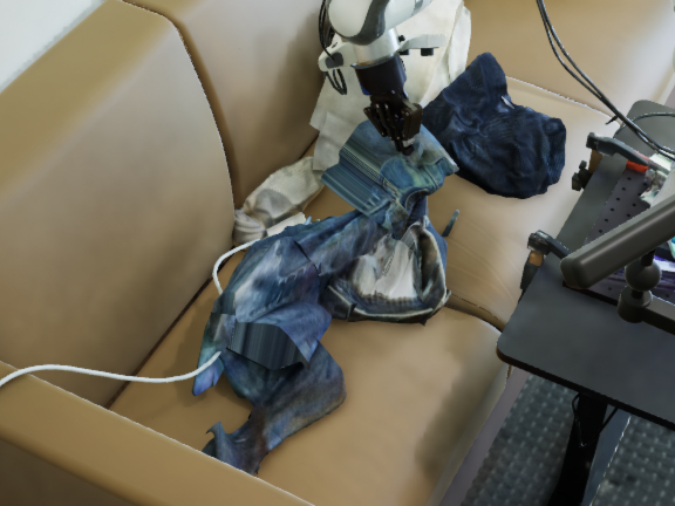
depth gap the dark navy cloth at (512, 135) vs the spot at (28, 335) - 0.50 meters
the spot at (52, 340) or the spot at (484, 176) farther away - The spot at (484, 176)
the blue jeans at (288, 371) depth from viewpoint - 2.06 meters
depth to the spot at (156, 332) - 2.23 meters
